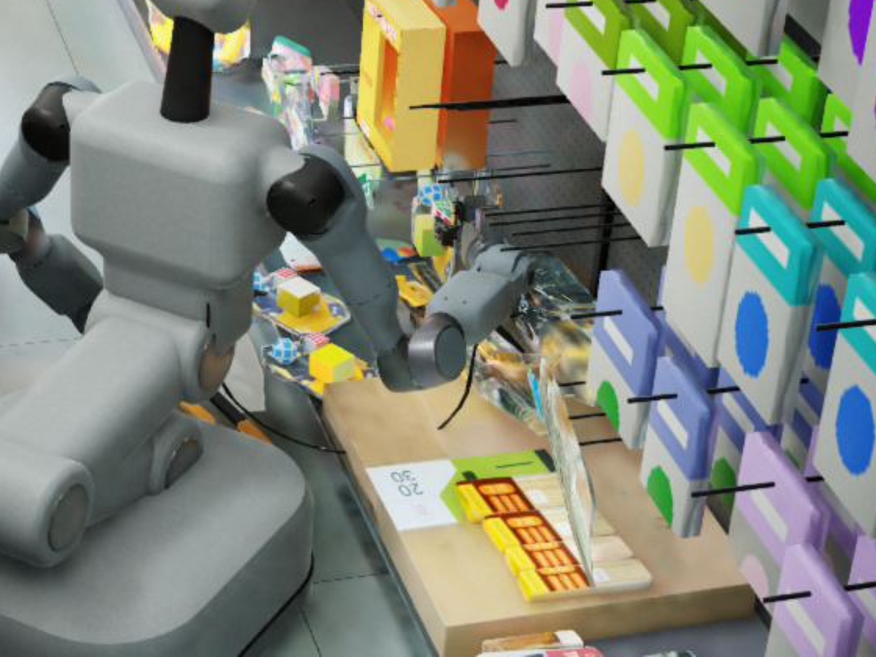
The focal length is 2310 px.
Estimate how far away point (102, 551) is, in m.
3.368
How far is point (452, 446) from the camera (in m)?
3.748
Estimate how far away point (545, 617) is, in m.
3.404
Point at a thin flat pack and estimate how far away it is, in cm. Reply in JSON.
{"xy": [565, 443], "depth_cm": 343.7}
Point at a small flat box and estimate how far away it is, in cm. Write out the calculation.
Position in the image: (549, 643)
Opposite edges: (483, 644), (580, 638)
Apparent size = sqrt((580 - 483)**2 + (644 - 638)**2) = 97 px
Real size ~ 14.4 cm
Distance from the camera = focal length * real size / apparent size = 2310 * 14.4 / 97 = 342.9 cm
